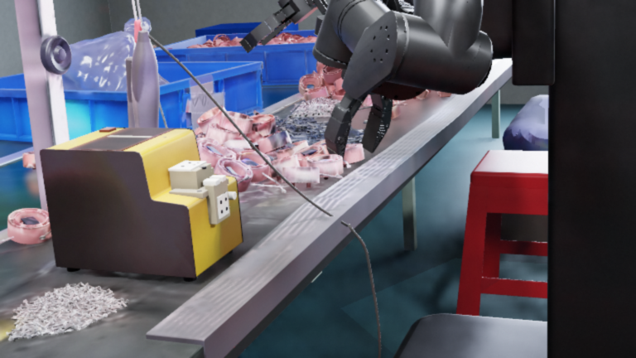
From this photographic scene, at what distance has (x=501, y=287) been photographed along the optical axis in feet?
7.719

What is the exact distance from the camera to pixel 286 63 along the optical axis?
7.589 feet

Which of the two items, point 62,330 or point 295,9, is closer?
point 62,330

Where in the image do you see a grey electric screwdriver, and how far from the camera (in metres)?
(141, 79), 1.050 metres

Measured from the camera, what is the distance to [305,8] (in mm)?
1688

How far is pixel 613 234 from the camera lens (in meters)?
1.299

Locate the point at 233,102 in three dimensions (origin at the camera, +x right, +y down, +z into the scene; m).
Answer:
(-0.182, -0.166, 1.876)

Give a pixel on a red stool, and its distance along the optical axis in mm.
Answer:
(514, 184), 2295 mm

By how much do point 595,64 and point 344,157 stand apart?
40.4 cm

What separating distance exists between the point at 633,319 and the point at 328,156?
0.529 m

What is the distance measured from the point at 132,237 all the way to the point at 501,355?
2.945 feet

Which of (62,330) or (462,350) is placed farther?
(462,350)

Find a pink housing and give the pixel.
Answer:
(353, 156)

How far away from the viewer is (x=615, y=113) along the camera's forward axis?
1.253 meters

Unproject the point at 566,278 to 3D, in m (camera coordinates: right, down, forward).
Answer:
(0.385, 0.154, 1.341)

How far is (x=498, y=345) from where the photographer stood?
1.652m

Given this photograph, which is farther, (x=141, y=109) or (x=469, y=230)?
(x=469, y=230)

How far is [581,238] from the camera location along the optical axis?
1316 mm

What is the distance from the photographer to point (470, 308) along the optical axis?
2392 mm

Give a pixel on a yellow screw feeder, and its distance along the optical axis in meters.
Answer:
(93, 220), 0.959 meters

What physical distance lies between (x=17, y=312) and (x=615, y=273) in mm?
871
